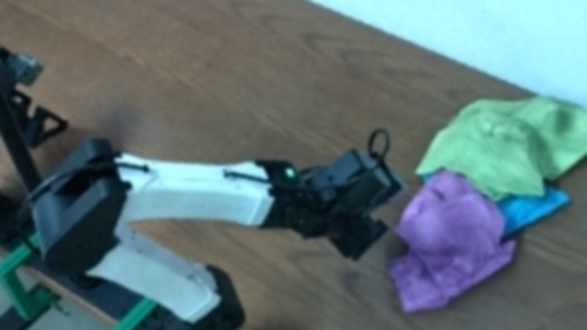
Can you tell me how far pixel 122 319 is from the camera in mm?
1303

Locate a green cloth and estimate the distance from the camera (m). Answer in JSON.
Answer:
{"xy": [541, 137], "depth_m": 1.455}

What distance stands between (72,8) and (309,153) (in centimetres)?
67.3

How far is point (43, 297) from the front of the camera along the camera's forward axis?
1489 millimetres

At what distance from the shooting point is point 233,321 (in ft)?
3.780

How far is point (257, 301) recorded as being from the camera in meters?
1.334

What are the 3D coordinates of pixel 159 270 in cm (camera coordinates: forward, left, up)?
(105.7, 15.5, -12.5)

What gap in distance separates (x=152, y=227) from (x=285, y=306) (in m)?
0.278

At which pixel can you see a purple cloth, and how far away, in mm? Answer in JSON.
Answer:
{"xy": [456, 255], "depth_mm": 1311}

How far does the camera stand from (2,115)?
3.679 feet

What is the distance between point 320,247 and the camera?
1392mm

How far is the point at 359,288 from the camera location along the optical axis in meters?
1.330

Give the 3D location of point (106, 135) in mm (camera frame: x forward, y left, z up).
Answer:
(1617, 330, 52)

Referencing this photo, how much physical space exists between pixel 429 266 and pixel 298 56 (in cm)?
59.3

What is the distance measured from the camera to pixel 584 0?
1404mm
